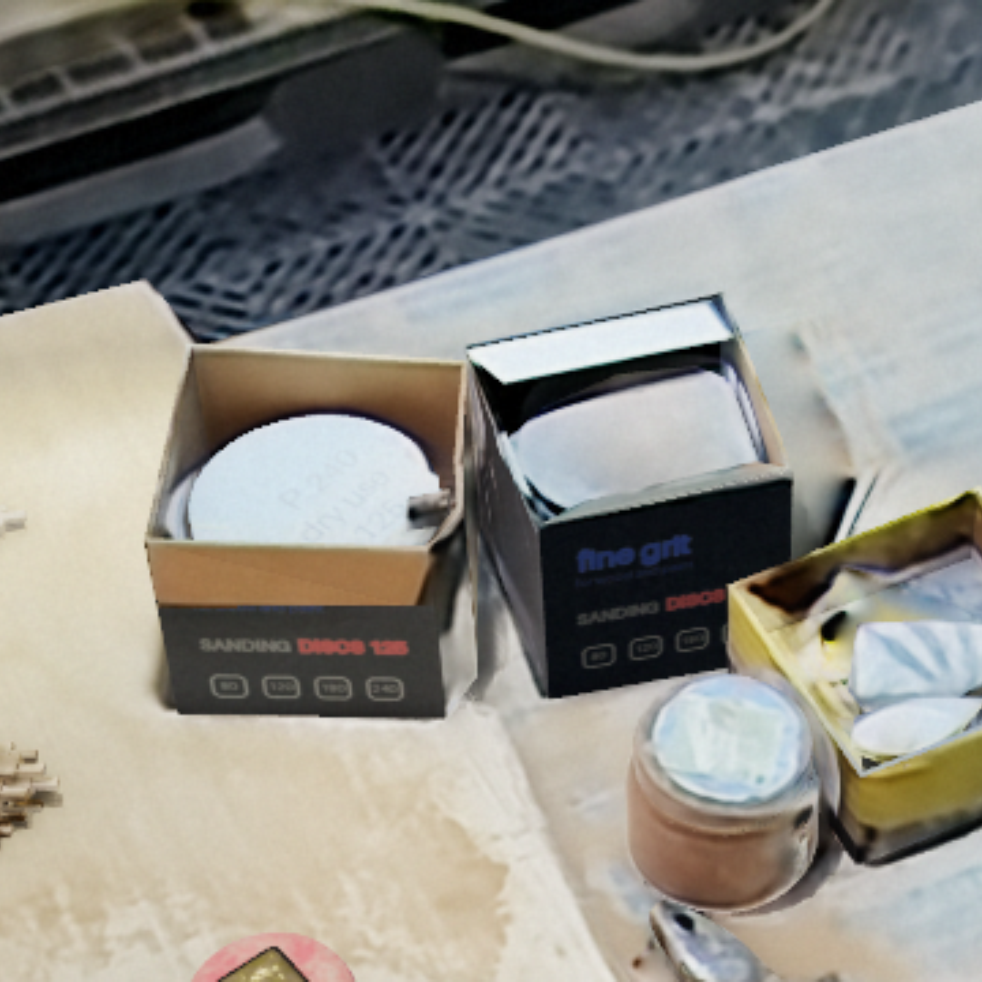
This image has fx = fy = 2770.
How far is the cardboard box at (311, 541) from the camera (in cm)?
130.5
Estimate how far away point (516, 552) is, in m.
1.310
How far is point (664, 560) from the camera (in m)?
1.273
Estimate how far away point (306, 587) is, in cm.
123.7
